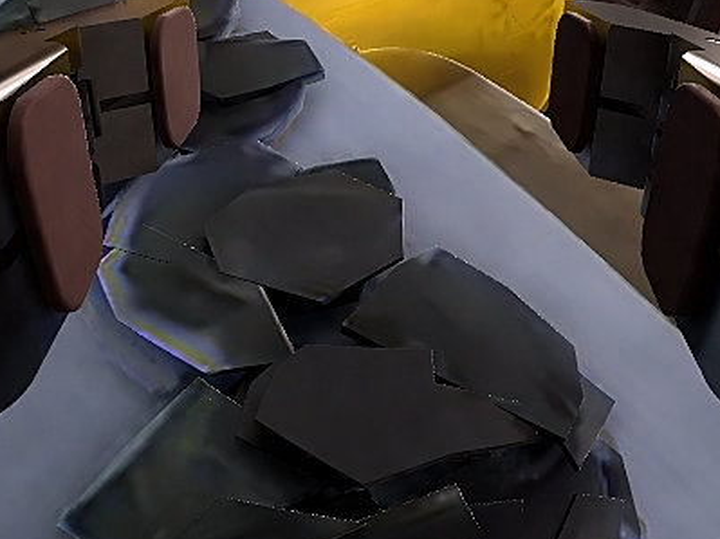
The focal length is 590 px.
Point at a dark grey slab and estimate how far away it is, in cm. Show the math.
Position in the image: (269, 242)
Opposite edges: (213, 255), (404, 226)
Span in the image = √((404 - 213)² + (255 - 226)²) = 193 px
Actual span ≈ 5.7 cm
Distance = focal length · actual span / span in the image = 590 · 5.7 / 193 = 17.4 cm
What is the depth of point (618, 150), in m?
0.115
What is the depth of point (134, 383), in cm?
14.6
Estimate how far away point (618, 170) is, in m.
0.117
